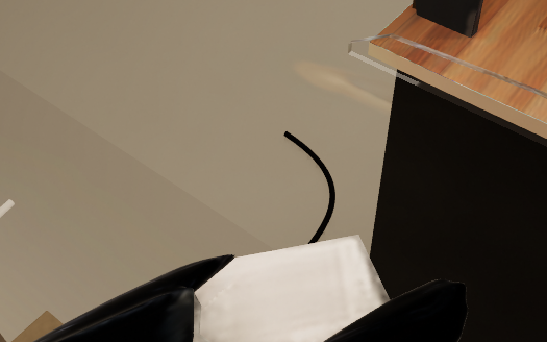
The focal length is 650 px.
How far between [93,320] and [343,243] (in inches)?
5.34

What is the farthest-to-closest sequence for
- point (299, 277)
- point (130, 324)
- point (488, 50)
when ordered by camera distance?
1. point (488, 50)
2. point (299, 277)
3. point (130, 324)

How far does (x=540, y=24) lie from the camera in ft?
1.545

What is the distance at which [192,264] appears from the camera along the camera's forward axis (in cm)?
31.9

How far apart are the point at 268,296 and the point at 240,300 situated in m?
0.015

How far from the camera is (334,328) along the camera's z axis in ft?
1.053

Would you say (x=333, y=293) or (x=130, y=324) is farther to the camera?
(x=333, y=293)

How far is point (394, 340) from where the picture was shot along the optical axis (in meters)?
0.293

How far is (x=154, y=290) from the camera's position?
306 millimetres

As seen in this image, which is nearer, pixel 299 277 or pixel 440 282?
pixel 440 282

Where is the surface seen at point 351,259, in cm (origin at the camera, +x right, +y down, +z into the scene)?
(4.2, 4.7, 34.8)

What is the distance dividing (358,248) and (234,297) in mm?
72

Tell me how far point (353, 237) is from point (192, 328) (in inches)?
4.37

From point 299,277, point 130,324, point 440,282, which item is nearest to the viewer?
point 130,324

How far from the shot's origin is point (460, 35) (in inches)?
18.30

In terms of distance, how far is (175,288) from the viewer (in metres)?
0.302

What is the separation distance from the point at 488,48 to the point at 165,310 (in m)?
0.296

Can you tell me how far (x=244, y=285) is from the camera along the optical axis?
0.339 meters

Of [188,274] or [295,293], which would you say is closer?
[188,274]

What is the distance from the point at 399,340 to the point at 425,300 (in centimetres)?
2.3

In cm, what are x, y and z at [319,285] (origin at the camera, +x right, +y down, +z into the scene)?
(2.4, 5.9, 33.8)

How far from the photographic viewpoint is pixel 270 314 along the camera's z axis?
327 millimetres

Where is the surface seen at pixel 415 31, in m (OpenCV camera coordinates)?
(0.103, -0.101, 0.469)
